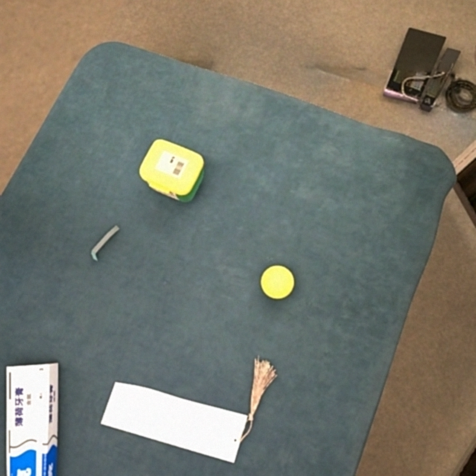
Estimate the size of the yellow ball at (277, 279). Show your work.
Physical size: about 4.9 cm
Opposite edges: (277, 266), (277, 298)
Apparent size = 298 - 266 = 32 px
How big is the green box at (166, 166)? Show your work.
Physical size: about 9.7 cm
Opposite edges: (145, 156), (200, 183)
Apparent size = sqrt((200 - 145)^2 + (183 - 156)^2) = 61 px
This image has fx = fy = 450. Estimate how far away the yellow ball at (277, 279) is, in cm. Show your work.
Depth = focal length * physical size / apparent size = 450 * 4.9 / 32 = 68.9 cm
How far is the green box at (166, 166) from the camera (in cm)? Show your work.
Depth = focal length * physical size / apparent size = 450 * 9.7 / 61 = 71.6 cm
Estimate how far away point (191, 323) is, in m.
0.712
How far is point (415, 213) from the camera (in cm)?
74.2
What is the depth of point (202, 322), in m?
0.711
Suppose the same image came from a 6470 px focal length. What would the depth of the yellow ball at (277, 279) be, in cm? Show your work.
Depth = focal length * physical size / apparent size = 6470 * 4.9 / 32 = 990.7 cm
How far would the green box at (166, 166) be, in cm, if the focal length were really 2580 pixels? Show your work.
Depth = focal length * physical size / apparent size = 2580 * 9.7 / 61 = 410.3 cm
